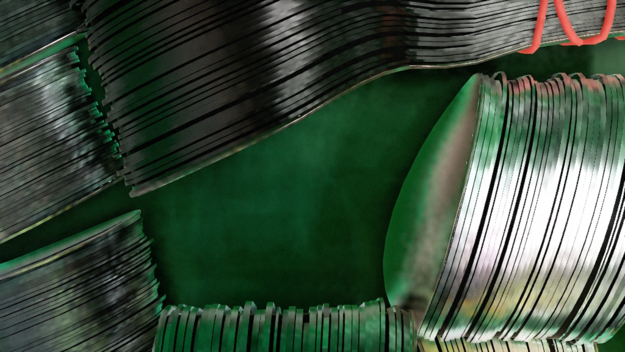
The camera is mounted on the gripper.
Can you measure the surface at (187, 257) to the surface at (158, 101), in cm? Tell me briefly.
The real-world distance between the surface at (187, 257) and the surface at (158, 101) is approximately 6.0 centimeters.
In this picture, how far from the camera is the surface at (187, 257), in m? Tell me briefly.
Relative to the camera, the surface at (187, 257) sits at a depth of 0.164 meters.
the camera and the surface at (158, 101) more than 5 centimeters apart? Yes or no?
yes
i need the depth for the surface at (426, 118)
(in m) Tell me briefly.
From the viewpoint of this photo, the surface at (426, 118) is 0.152 meters away.
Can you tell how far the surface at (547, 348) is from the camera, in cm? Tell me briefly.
In camera coordinates, the surface at (547, 348) has a depth of 14.2 centimeters.
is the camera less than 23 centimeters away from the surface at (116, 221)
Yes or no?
yes
